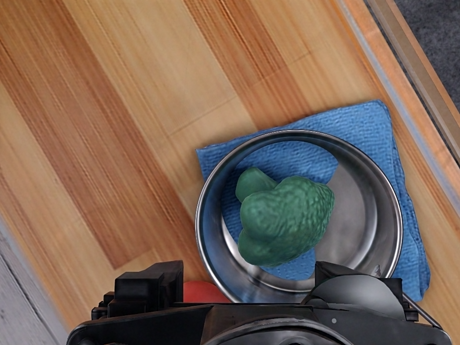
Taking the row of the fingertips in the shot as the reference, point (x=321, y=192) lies above it.
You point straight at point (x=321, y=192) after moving 1.3 inches right and 1.6 inches up.
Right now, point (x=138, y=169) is 4.3 inches from the gripper tips.
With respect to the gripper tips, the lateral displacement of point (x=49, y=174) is 4.7 inches left.
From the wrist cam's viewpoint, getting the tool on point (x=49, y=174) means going up.
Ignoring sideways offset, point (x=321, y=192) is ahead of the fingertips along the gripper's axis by 0.6 inches.
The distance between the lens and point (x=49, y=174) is 10.5 inches.
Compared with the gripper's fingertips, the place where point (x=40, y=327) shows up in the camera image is lower.
